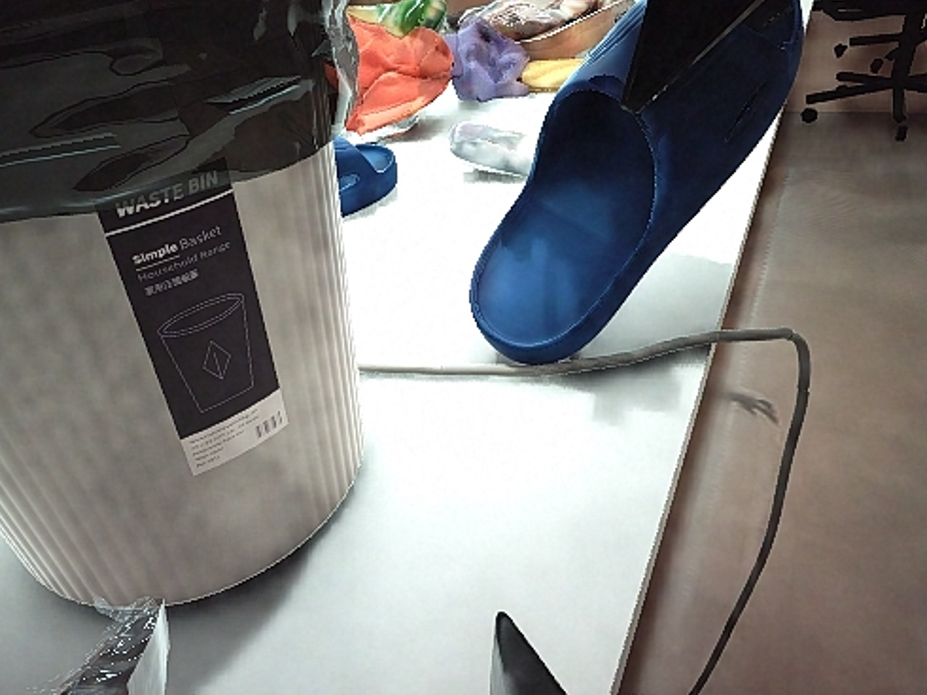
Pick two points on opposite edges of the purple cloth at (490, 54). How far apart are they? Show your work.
Real size ≈ 10.3 cm
Edge pixels: (490, 24), (490, 99)
Size in the image = 99 - 24 = 75 px
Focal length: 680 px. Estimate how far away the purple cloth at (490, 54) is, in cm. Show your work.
Depth = focal length · real size / size in the image = 680 · 10.3 / 75 = 93.4 cm
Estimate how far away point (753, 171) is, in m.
0.628
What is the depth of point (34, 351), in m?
0.216
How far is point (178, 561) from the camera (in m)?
0.282
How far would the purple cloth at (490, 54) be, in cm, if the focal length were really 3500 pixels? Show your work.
Depth = focal length · real size / size in the image = 3500 · 10.3 / 75 = 480.7 cm
